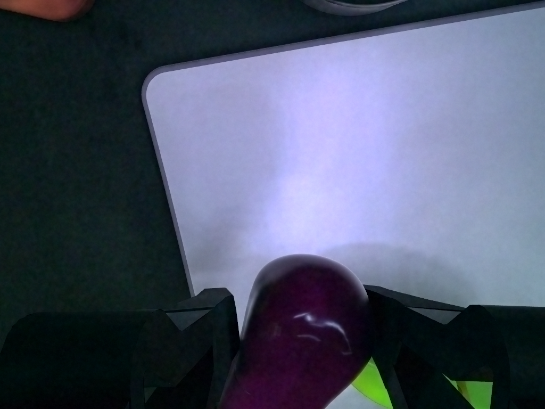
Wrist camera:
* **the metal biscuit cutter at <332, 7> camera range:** 167 millimetres.
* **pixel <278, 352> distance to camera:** 119 millimetres.
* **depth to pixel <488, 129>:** 191 millimetres.
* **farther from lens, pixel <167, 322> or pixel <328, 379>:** Pixel <328, 379>.
